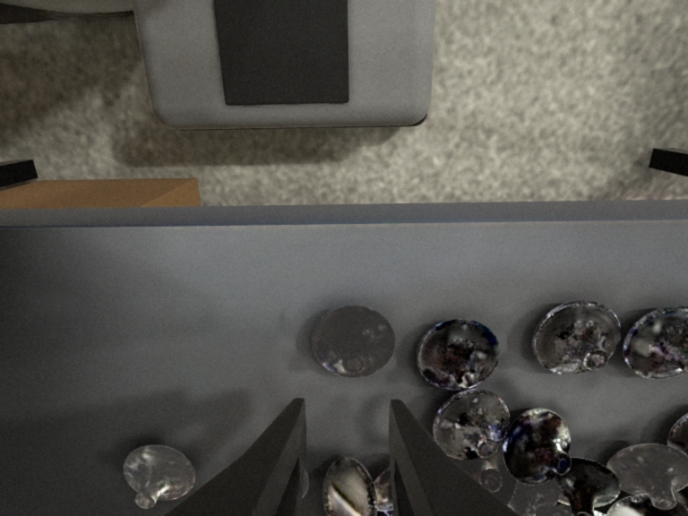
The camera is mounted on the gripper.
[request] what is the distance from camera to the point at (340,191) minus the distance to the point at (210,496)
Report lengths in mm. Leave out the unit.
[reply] 841
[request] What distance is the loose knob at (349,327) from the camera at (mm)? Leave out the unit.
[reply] 144
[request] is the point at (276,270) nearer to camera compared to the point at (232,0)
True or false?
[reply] true
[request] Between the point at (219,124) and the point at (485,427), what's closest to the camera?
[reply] point at (485,427)
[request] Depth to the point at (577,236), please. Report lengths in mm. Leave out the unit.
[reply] 140
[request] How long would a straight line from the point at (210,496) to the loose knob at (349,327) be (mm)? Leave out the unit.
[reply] 84
